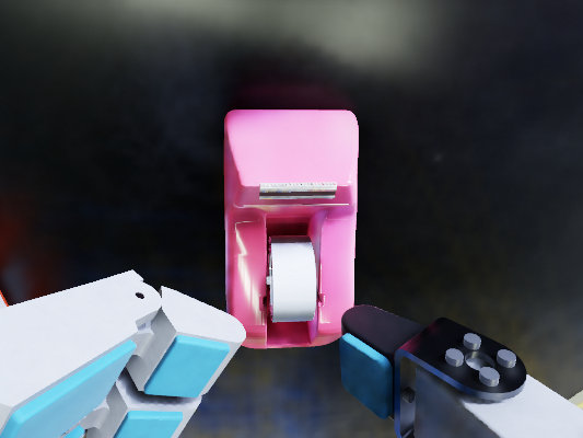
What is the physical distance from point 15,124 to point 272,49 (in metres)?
0.097

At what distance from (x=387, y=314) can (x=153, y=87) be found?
111 mm

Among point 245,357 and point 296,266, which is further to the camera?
point 245,357

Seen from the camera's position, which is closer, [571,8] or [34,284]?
[571,8]

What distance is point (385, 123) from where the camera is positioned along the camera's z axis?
14.1 cm

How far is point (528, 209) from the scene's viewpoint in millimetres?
179

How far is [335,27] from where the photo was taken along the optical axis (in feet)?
0.385

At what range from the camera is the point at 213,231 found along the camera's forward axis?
170mm

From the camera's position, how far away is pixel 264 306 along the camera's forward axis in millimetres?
140

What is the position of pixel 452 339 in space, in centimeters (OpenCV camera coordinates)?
(4.2, 3.2, 9.5)

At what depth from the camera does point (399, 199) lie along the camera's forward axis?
168mm

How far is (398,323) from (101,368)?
8.2 cm

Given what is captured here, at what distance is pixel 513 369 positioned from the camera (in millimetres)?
84

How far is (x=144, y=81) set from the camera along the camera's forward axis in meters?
0.122

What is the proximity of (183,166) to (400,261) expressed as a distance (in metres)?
0.124

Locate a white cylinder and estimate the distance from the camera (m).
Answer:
(289, 258), 0.135 m

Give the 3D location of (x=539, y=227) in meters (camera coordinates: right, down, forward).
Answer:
(0.128, 0.004, 0.188)

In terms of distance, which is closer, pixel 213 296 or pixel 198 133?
pixel 198 133
